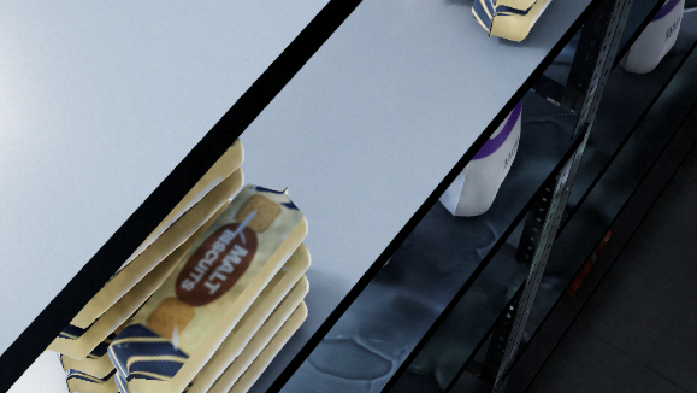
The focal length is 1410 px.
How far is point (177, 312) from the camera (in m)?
1.028
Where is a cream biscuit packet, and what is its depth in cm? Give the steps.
Position in the image: (179, 328)
Opposite edges: (127, 390), (288, 197)
Size in the image = √((288 - 127)² + (390 - 197)²) = 251 px
Physical size ≈ 19.6 cm
Depth = focal length × physical size / size in the image = 1410 × 19.6 / 251 = 110.1 cm
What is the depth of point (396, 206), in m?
1.286
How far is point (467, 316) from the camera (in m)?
2.101
